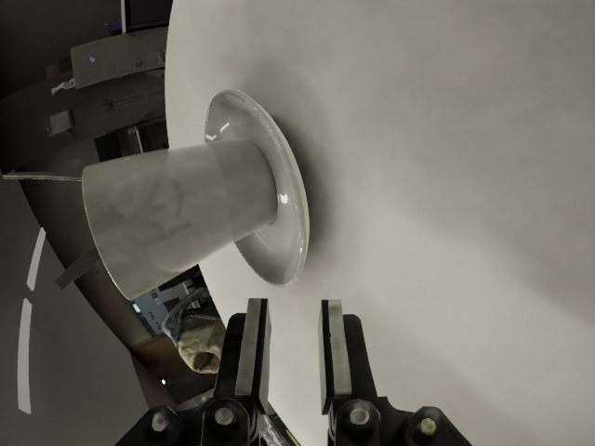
Which is at less depth: the spot at [284, 271] or the spot at [259, 364]? Reply in plain English.
Answer: The spot at [259, 364], I think.
Is the small white saucer at [233, 114] more in the foreground than the spot at [127, 192]? (Y/N)
Answer: N.
what depth is the spot at [354, 360] at
Round it. Reply in plain English.
Answer: Maybe 8 cm.
Looking at this photo, what's the depth of the white mug at [216, 188]? Round it. Reply in plain English.
Answer: Around 14 cm.
farther from camera: the spot at [139, 237] or the spot at [265, 221]? Reply in plain English.
Answer: The spot at [265, 221], it's more distant.
What distance separates the spot at [132, 260] from the camera? Round it. Reply in plain English.
Answer: 11 cm.
Find the real distance, not the image one, between the small white saucer at [233, 114] and the white mug at [216, 188]. Round it. Reply in plain English.
Answer: My estimate is 7 cm.
